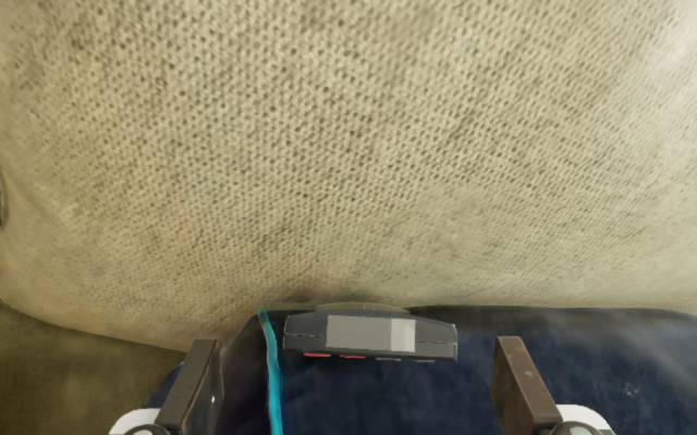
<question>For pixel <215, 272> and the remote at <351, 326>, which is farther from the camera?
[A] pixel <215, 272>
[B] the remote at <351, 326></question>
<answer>[A] pixel <215, 272></answer>
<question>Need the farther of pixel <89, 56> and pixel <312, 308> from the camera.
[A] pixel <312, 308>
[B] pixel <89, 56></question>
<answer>[A] pixel <312, 308></answer>
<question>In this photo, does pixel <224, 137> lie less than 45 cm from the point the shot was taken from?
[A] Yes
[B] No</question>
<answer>[A] Yes</answer>
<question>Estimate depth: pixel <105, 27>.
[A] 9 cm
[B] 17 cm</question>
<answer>[B] 17 cm</answer>
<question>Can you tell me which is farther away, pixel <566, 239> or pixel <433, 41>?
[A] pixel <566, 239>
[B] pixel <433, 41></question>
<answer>[A] pixel <566, 239></answer>
